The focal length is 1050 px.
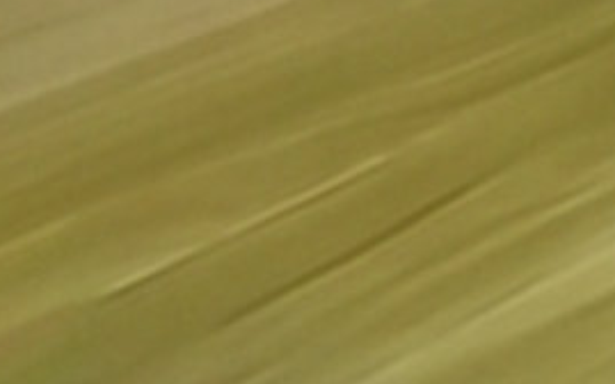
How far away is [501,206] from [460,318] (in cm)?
4.2

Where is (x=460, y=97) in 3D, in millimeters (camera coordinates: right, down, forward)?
(50, -32, 354)

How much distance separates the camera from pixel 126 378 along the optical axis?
289mm

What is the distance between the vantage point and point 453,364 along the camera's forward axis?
0.990 feet

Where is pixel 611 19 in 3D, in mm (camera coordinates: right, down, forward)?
(106, -61, 380)

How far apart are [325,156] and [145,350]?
0.087 m

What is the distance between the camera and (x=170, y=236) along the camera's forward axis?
31.4 cm

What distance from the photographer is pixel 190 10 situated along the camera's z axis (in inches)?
14.36

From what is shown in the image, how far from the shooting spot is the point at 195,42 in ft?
1.171

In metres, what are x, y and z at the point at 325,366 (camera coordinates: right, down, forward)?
(0.005, 0.048, 0.297)

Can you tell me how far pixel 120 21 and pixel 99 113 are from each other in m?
0.041

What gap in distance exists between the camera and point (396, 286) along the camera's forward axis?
313 millimetres

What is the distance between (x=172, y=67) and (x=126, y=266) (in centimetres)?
7.7

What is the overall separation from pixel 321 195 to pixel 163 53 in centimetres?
7.6

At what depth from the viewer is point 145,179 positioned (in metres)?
0.325

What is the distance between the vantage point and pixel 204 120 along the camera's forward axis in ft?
1.113

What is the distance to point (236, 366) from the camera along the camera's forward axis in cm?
29.4
